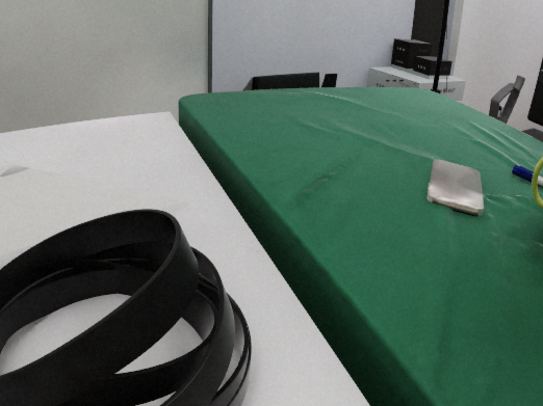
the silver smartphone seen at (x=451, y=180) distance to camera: 558 millimetres.
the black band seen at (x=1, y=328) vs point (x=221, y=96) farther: Point (x=221, y=96).
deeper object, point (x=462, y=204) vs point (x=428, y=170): Point (x=428, y=170).
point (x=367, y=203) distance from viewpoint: 498 millimetres.
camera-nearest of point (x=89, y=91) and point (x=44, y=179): Point (x=44, y=179).
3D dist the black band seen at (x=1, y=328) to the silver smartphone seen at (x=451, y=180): 546 millimetres.
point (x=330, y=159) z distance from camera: 607 millimetres.
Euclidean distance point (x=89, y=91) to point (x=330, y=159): 1119 millimetres.
